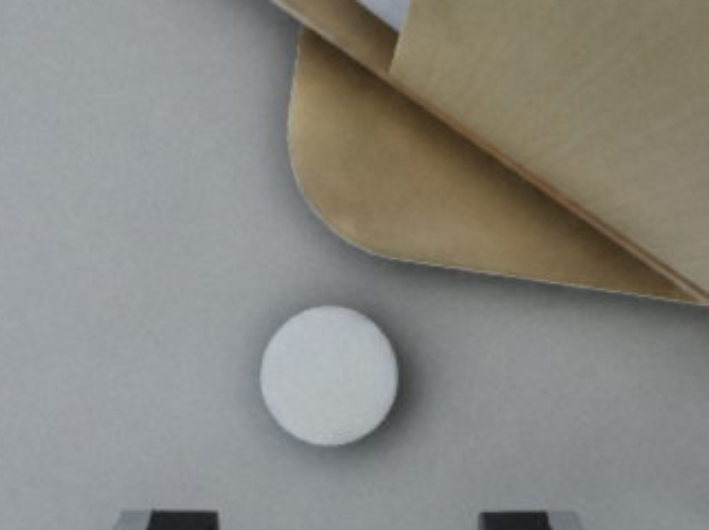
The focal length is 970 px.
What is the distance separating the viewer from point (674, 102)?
117mm

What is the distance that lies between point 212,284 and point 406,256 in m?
0.043

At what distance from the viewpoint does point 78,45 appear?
0.214 m

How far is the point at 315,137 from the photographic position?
8.04 inches

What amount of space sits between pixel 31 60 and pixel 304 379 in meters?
0.093

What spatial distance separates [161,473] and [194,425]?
13 millimetres

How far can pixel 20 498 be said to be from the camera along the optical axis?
0.210 m

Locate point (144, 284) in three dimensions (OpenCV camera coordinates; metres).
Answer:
(-0.046, 0.004, 0.212)

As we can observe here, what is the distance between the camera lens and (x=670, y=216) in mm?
159

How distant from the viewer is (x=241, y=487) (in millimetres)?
211

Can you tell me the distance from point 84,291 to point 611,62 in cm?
13.4

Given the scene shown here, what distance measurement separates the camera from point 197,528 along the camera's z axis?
14.2cm

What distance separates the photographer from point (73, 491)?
0.210 metres

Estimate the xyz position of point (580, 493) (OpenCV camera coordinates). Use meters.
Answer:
(0.049, 0.050, 0.213)

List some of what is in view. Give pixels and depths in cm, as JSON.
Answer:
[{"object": "white bottle cap", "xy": [344, 377], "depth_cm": 20.2}]
